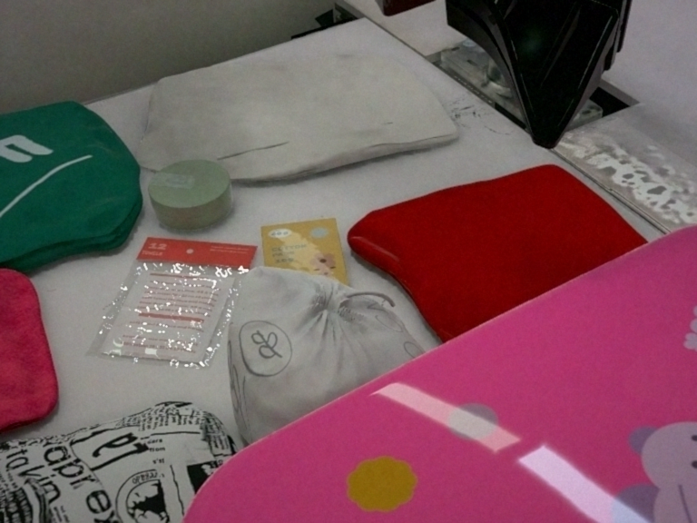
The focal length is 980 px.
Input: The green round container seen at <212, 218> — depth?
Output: The depth is 89.4 centimeters.
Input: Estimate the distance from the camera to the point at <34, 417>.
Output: 72.1 centimeters.
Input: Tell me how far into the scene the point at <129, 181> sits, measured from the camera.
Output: About 93.0 centimeters from the camera.
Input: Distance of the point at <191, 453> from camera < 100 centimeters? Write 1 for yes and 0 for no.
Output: 1
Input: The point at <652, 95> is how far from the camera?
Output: That's 102.5 centimeters.
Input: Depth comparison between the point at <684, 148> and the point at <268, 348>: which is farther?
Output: The farther one is the point at <684, 148>.
